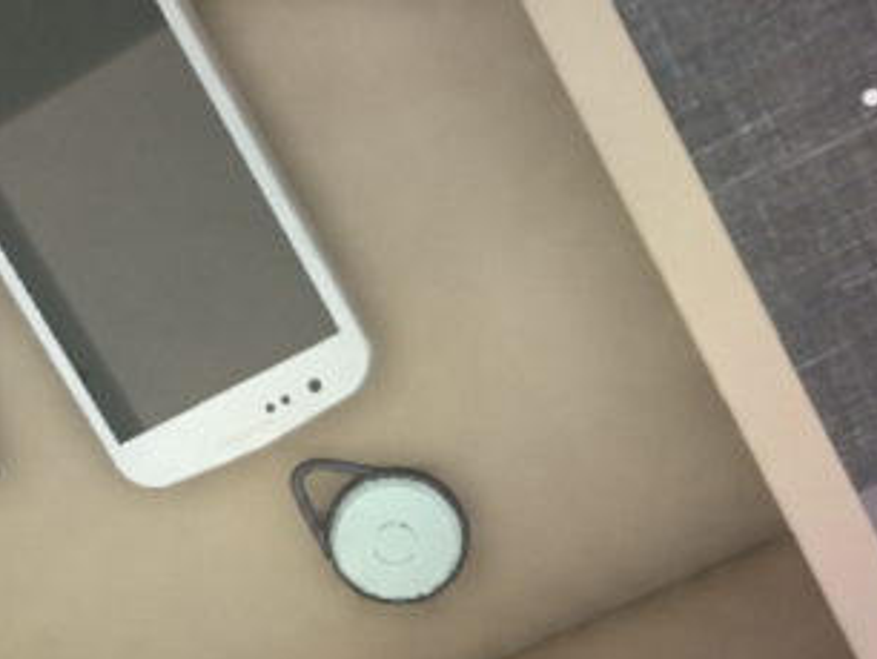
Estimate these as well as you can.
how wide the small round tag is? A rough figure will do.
4 cm.
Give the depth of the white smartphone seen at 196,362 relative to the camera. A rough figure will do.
34 cm.
